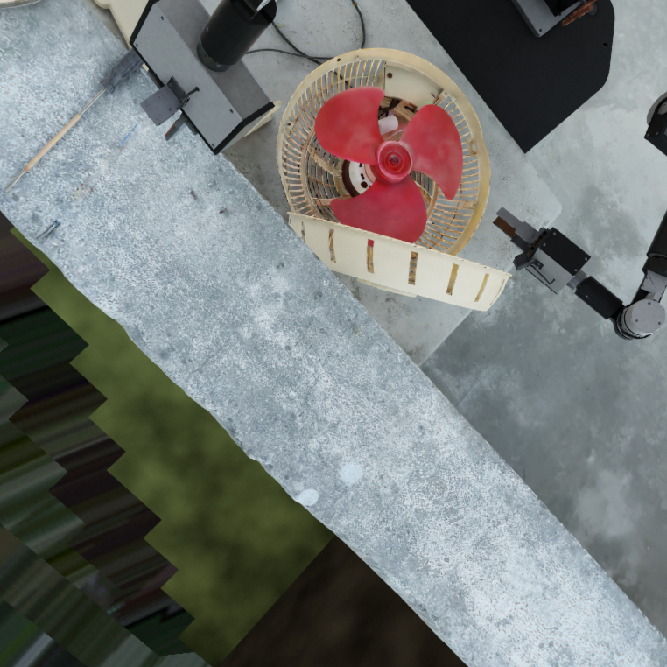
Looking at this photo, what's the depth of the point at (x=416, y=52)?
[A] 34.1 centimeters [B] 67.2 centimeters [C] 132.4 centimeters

[C] 132.4 centimeters

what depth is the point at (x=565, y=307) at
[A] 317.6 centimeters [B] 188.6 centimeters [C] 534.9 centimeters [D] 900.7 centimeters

[B] 188.6 centimeters

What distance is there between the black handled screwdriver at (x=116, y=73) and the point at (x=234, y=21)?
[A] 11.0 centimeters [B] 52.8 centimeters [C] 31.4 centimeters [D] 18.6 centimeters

[C] 31.4 centimeters

